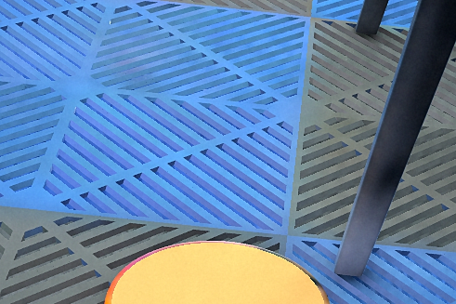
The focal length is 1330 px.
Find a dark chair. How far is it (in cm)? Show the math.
Location: (416, 66)
Endpoints: (381, 114), (420, 129)
Apparent span = sqrt((420 - 381)^2 + (129 - 114)^2) = 42 px
True span ≈ 3.0 cm
Depth = focal length * true span / apparent span = 1330 * 3.0 / 42 = 95.0 cm
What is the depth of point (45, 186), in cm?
105.6
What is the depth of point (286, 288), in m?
0.924
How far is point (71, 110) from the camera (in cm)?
115.2
